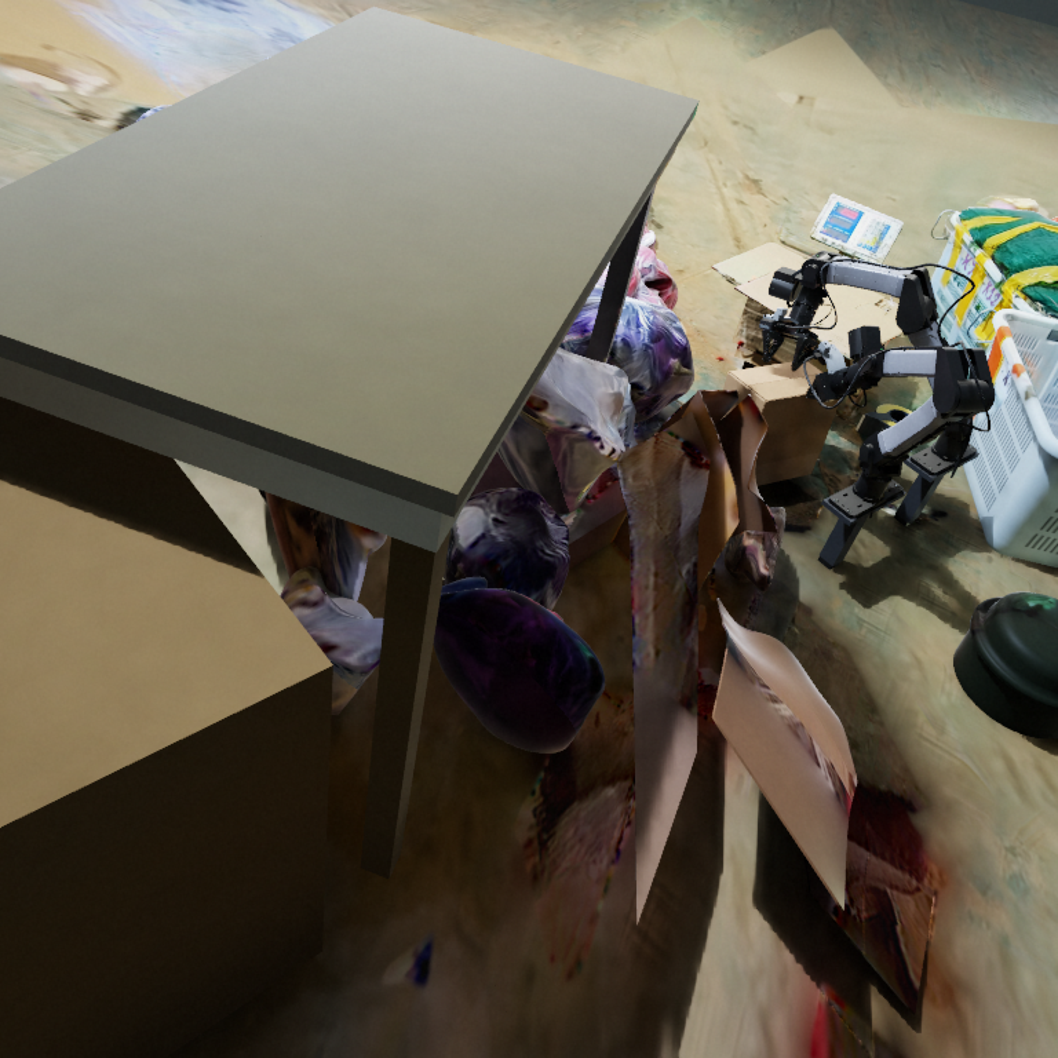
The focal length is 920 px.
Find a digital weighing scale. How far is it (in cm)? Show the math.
Pixel: (841, 232)
Opposite edges: (818, 216), (891, 246)
Span in the image = √((891 − 818)² + (246 − 216)²) = 79 px
Actual span ≈ 23.7 cm
Distance = focal length × actual span ÷ span in the image = 920 × 23.7 ÷ 79 = 276.0 cm
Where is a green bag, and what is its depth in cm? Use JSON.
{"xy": [1033, 233], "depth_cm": 271.7}
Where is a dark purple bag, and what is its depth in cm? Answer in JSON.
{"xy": [525, 661], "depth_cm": 147.6}
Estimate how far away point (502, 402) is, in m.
1.001
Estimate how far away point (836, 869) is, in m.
1.361
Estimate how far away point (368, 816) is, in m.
1.374
